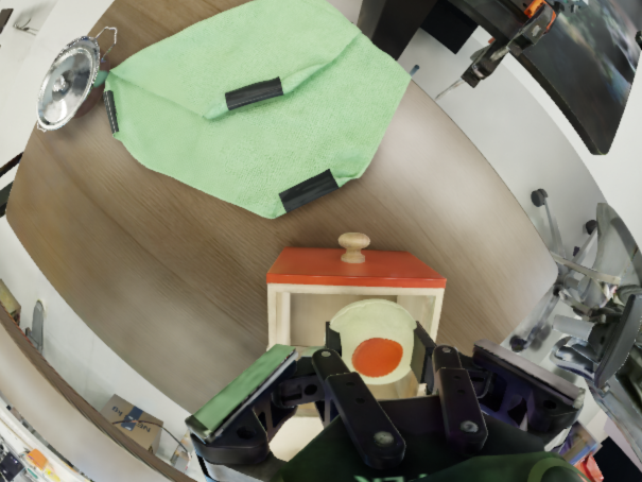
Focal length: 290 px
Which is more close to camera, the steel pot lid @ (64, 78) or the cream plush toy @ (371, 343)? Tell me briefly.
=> That's the cream plush toy.
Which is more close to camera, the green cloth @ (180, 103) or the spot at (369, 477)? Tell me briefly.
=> That's the spot at (369, 477).
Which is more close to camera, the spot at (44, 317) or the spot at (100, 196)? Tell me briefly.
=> That's the spot at (100, 196).
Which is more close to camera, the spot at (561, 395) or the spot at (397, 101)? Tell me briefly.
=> That's the spot at (561, 395).
